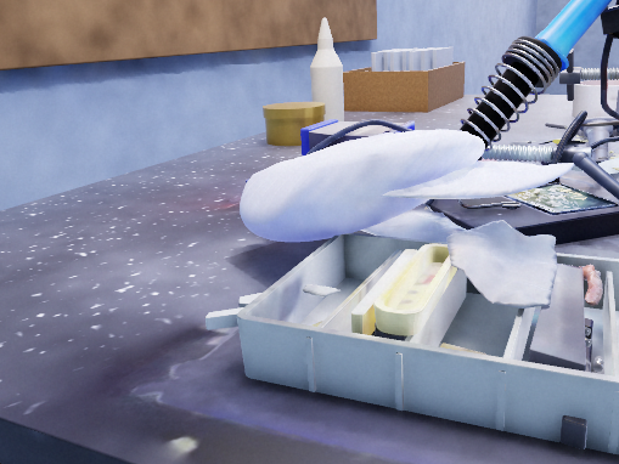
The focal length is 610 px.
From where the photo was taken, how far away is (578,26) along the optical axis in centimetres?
39.2

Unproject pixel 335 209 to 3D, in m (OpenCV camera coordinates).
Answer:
(0.014, -0.012, 0.325)

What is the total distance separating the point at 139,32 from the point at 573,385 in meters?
0.65

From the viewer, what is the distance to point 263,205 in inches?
14.23

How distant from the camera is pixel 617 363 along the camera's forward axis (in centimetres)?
21.1

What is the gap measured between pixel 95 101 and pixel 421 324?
1.839ft

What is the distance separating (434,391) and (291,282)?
0.10 metres

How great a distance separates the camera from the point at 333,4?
1130 millimetres

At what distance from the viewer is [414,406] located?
0.759 feet

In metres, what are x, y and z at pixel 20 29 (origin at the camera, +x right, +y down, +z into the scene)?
(-0.273, -0.192, 0.580)

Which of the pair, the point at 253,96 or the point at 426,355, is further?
the point at 253,96

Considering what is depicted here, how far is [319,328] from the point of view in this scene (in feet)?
0.79

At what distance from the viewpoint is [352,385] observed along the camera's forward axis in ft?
0.79

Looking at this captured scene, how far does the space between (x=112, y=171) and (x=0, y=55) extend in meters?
0.19

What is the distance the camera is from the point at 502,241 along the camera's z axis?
12.06 inches

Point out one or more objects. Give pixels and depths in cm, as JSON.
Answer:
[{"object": "white plastic bag", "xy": [356, 199], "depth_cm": 32.0}, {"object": "glue bottle", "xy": [331, 77], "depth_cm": 90.9}, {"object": "pale yellow oval case", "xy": [411, 299], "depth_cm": 26.3}]
